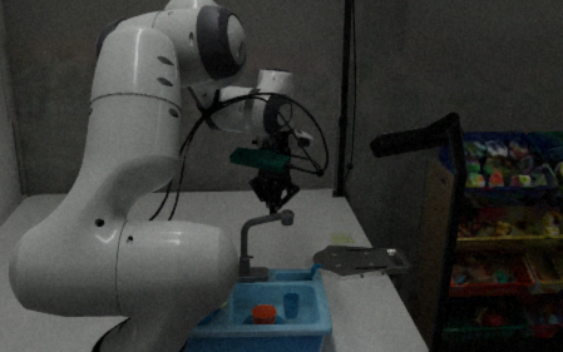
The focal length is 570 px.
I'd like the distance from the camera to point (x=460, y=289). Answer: 7.1 ft
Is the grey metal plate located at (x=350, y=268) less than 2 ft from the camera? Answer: no
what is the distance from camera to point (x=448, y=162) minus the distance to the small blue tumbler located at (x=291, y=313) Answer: 2.4 ft
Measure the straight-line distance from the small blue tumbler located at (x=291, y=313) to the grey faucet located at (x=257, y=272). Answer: 0.4 ft
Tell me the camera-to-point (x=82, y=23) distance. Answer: 6.5 ft
